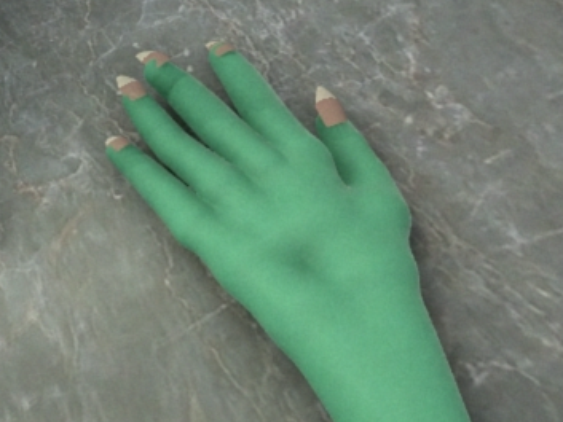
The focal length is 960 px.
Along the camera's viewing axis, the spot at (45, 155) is 40.5 centimetres out.
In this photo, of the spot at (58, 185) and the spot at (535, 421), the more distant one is the spot at (58, 185).
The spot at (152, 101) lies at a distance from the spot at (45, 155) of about 5.2 centimetres.
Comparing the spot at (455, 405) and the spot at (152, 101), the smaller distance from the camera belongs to the spot at (455, 405).
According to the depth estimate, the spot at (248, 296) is 32.9 centimetres from the camera.
